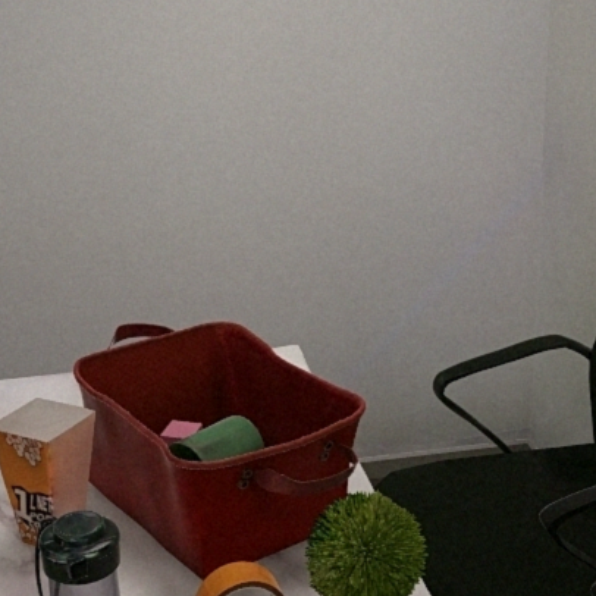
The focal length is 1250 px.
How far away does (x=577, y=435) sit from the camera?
113.56 inches

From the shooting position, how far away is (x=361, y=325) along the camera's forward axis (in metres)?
2.995

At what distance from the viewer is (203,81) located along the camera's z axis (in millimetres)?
2708

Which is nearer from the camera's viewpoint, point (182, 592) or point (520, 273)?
point (182, 592)

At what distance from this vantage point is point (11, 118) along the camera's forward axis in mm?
2656

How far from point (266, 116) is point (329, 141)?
0.515 ft

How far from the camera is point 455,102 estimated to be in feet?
9.307

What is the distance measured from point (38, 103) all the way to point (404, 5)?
2.689 ft

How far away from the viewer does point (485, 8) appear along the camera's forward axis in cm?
277.0

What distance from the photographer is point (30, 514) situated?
61.50 inches

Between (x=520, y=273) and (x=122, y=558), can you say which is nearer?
(x=122, y=558)

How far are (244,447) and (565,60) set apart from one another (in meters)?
1.440

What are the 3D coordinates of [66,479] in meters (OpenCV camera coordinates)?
(-0.285, 0.224, 1.545)

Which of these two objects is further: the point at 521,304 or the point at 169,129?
the point at 521,304

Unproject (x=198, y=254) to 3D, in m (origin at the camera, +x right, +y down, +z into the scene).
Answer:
(-0.226, -0.099, 2.850)

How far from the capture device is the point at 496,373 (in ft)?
10.220

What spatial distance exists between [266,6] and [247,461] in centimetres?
147.0
